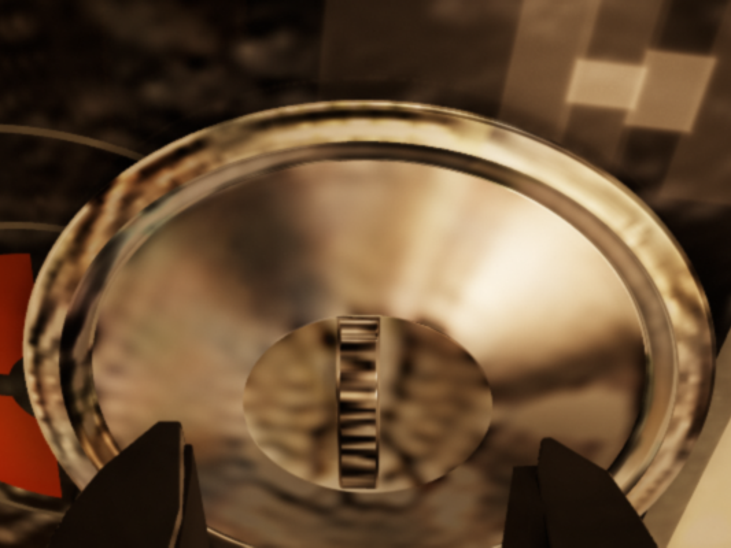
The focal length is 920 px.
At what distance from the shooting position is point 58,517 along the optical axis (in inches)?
6.19

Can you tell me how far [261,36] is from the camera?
0.10 metres

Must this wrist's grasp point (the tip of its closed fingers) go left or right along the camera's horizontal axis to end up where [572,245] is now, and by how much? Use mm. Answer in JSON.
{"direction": "right", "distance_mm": 28}

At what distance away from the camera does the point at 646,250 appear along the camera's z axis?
117mm

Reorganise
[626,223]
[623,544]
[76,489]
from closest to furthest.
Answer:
[623,544]
[626,223]
[76,489]

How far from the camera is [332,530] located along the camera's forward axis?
15.4 centimetres

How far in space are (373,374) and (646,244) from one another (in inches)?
1.55

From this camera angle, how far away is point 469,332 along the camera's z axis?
12.6 cm

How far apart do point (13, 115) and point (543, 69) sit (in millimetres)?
64

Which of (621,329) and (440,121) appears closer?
(440,121)

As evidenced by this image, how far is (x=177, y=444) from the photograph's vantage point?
10.8cm

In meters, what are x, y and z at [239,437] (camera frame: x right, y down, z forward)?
(-0.019, 0.025, 0.139)

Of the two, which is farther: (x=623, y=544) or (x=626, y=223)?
(x=626, y=223)

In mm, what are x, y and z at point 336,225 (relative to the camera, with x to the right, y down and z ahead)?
(-4, -6, 118)

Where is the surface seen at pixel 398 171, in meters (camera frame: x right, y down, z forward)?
(0.004, -0.013, 0.113)

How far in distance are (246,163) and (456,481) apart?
64 mm

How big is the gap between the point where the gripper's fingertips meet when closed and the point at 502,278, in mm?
34

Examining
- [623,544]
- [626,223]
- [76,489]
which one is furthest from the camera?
[76,489]

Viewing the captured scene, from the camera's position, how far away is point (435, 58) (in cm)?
10.6

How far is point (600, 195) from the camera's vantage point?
11.2cm

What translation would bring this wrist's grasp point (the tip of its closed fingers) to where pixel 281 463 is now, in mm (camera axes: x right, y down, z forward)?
(-12, 1, 26)

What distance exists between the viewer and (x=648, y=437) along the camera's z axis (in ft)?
0.46

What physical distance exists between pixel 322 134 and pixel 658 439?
71 mm

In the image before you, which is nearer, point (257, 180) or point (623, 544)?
point (623, 544)

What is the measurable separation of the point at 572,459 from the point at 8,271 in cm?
7.9

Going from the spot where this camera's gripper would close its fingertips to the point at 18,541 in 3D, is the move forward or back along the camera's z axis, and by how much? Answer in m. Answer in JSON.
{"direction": "forward", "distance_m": 0.046}

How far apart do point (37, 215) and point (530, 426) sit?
0.250 ft
